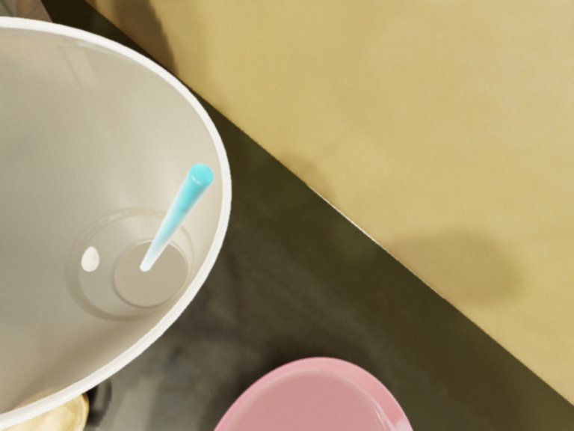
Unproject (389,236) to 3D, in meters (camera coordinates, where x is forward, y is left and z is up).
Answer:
(0.275, -0.112, -0.023)

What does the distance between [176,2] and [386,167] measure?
0.229m

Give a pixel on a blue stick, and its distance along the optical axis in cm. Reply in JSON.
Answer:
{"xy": [178, 209], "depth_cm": 8.7}

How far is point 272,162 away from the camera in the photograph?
283 mm

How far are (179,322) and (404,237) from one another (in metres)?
0.228

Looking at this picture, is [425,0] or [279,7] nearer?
[425,0]

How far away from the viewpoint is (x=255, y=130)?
0.279 metres

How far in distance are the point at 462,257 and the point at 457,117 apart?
142 millimetres

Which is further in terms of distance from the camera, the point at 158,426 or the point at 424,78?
the point at 158,426

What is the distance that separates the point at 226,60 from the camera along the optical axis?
0.753ft

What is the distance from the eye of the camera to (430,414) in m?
0.242

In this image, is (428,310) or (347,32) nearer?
(347,32)

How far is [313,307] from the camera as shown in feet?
0.795

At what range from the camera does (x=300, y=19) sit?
165 mm

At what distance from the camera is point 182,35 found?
0.784 feet

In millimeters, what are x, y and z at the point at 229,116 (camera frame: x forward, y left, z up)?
(288, 66, 114)

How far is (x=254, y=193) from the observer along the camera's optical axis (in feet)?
0.865

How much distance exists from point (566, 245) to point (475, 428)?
209 mm
